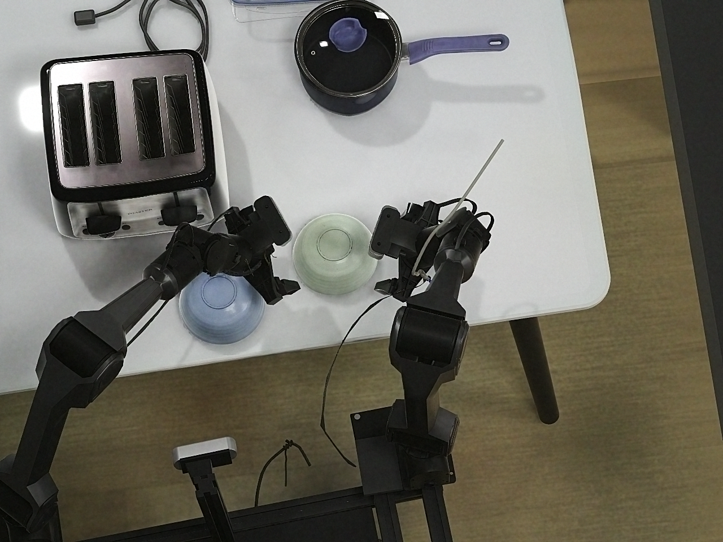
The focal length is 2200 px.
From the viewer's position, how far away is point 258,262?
3195 mm

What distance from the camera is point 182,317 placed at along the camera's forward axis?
3329 mm

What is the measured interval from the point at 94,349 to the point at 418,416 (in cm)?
45.1

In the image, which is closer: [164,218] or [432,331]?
[432,331]

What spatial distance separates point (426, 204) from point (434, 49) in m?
0.270

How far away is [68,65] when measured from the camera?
10.829 feet

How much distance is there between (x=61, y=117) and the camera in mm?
3356

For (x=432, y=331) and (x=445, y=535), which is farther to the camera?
(x=445, y=535)

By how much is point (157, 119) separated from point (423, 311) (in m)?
0.611

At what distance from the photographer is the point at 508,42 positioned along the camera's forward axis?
132.85 inches

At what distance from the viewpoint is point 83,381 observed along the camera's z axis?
2933 millimetres

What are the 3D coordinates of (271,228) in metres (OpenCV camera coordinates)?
(-0.131, -0.062, 3.182)

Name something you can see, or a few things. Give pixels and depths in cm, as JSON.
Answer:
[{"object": "green bowl", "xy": [331, 261], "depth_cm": 330.8}, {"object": "dark blue saucepan", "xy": [417, 47], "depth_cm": 339.3}, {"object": "cookware", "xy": [334, 48], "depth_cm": 337.2}]

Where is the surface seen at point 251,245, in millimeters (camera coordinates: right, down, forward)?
(-159, -36, 3185)

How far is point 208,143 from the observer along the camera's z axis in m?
3.255

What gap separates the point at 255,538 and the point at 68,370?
496mm

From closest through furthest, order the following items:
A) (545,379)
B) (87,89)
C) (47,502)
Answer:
(47,502) < (87,89) < (545,379)

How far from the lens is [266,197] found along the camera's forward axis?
3194 millimetres
